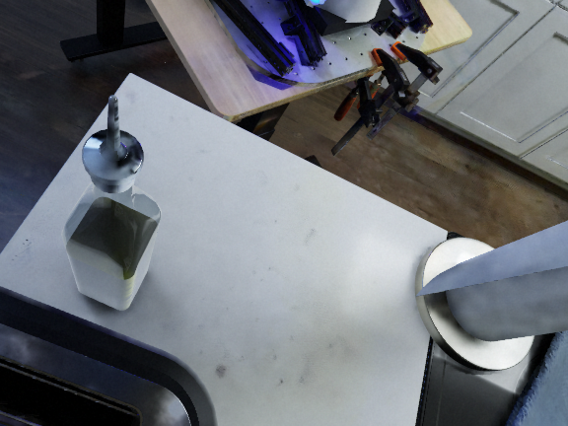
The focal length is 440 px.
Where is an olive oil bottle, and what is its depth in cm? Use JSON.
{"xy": [100, 244], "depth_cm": 29.2}
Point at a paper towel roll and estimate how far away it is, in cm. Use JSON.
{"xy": [509, 279], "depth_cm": 45.7}
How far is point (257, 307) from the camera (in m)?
0.490
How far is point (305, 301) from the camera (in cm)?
50.8
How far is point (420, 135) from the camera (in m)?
1.958
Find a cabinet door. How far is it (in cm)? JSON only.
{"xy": [561, 79], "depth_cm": 155.1}
